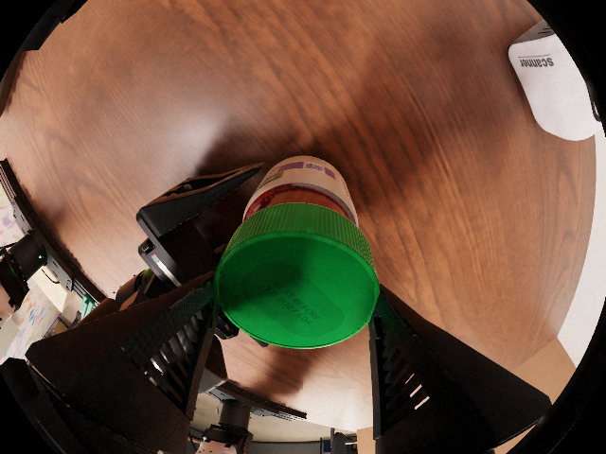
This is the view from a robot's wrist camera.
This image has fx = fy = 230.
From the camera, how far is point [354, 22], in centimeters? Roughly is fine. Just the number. 11
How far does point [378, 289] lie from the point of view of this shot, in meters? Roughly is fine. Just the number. 0.08
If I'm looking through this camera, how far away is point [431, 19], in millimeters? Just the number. 101
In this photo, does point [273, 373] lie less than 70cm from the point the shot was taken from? yes
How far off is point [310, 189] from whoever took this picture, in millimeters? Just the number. 109
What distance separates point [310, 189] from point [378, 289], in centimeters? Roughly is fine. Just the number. 6
